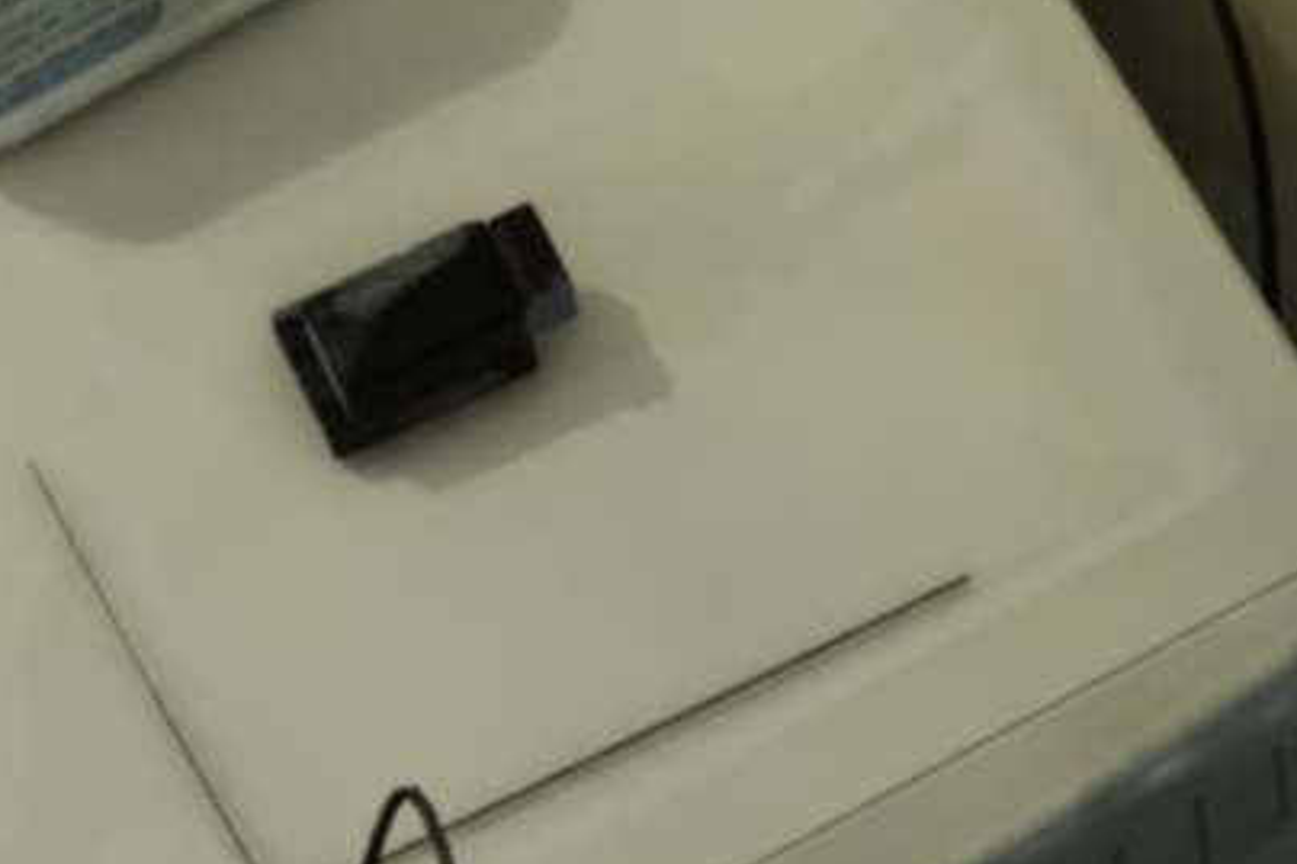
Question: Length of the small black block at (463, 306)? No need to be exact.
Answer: 11 cm

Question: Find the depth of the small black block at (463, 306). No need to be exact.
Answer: 252 cm

